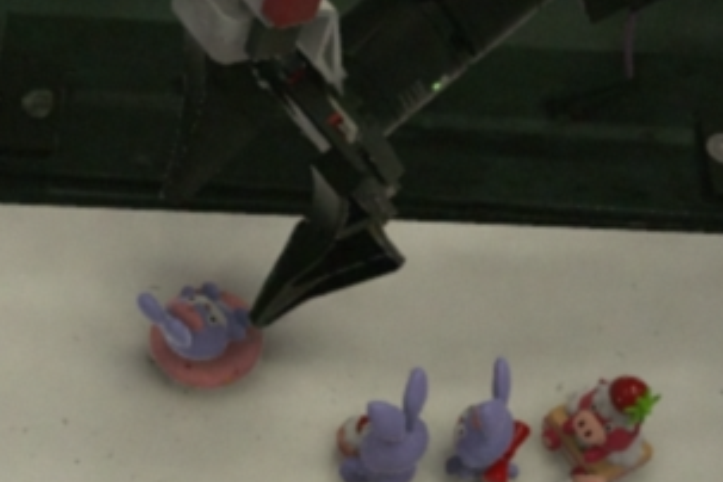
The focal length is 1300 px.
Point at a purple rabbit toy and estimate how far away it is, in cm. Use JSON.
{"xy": [192, 344], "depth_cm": 69.2}
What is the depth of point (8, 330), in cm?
74.2
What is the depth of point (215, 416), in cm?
72.2
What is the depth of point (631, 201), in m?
0.82
